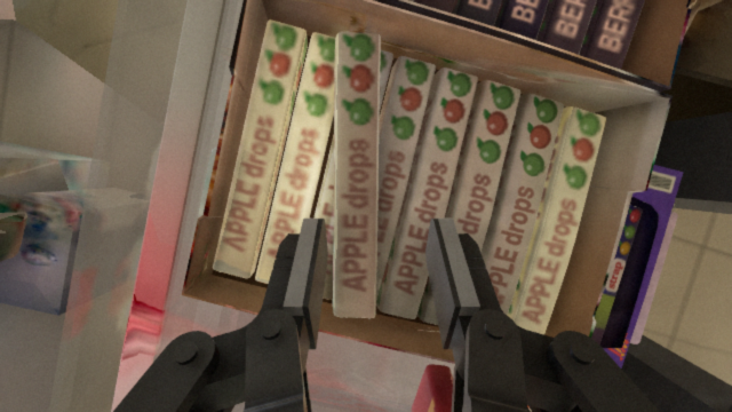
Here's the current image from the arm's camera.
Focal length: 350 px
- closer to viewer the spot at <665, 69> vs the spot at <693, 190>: the spot at <665, 69>
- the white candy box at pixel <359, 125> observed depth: 0.127 metres
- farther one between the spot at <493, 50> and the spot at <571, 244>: the spot at <571, 244>
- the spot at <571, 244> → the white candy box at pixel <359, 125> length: 0.102 metres
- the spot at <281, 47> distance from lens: 0.139 metres
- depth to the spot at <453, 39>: 0.127 metres
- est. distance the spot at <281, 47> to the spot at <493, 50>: 0.081 metres
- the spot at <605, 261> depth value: 0.136 metres
